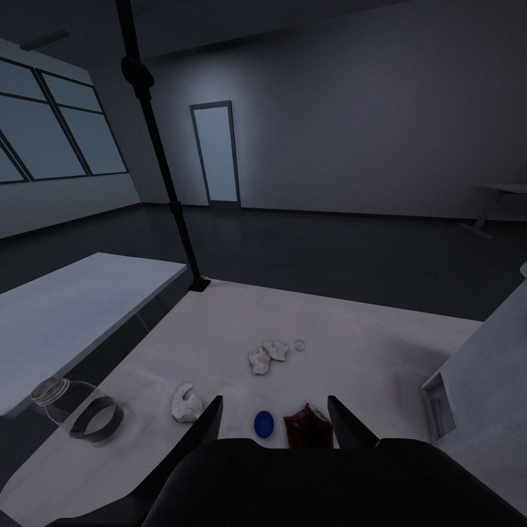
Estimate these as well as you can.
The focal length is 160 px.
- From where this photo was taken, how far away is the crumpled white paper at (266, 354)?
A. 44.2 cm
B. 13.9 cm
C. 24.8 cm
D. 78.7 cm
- A. 44.2 cm
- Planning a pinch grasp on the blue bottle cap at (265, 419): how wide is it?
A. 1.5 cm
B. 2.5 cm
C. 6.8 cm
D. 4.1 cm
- D. 4.1 cm
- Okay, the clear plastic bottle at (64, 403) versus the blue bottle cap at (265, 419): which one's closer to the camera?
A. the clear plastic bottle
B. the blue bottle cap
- A. the clear plastic bottle
